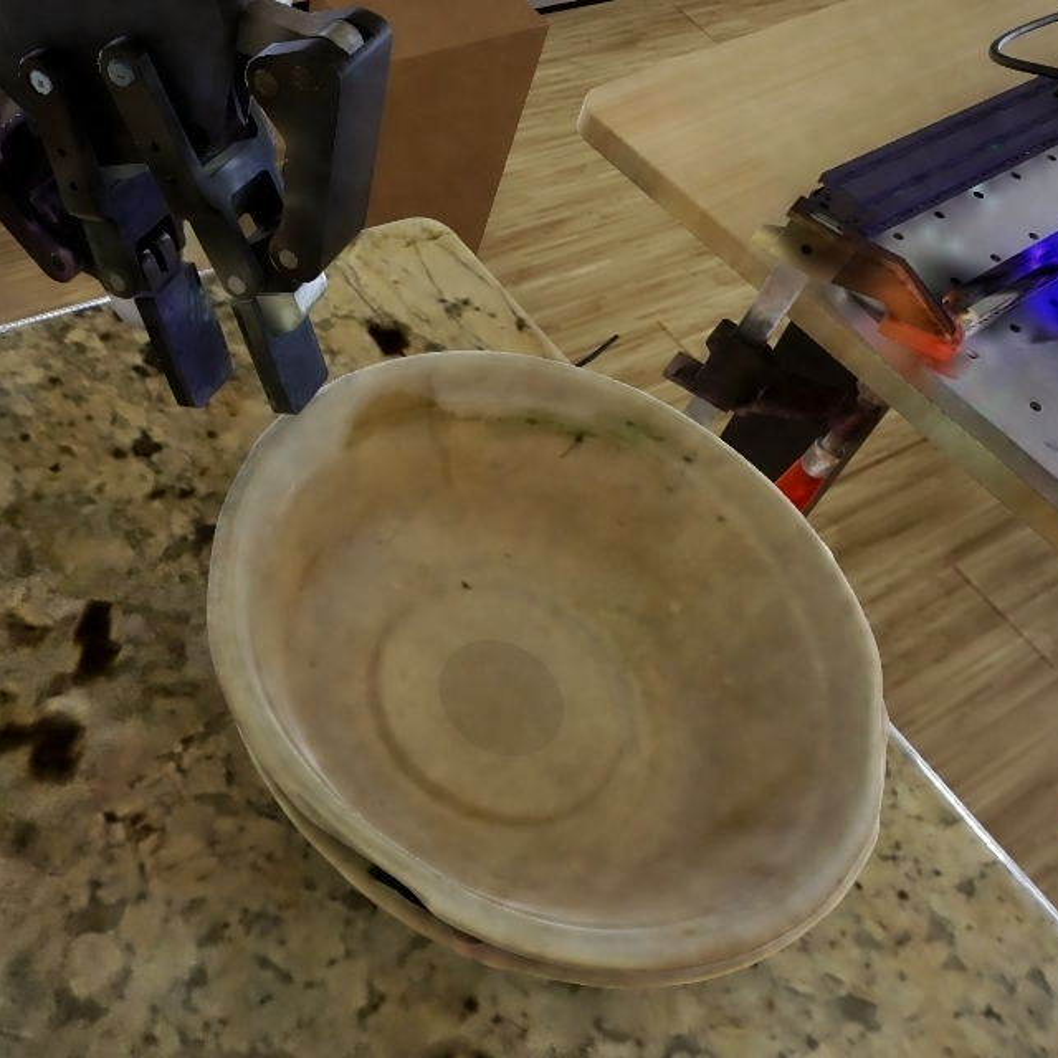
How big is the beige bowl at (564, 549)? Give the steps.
True size ≈ 20.4 cm
Edges: (260, 436), (844, 878)
Size in the image = √((844 − 260)² + (878 − 436)²) = 732 px
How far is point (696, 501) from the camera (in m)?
0.41
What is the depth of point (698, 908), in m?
0.32
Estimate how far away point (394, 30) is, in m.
1.55
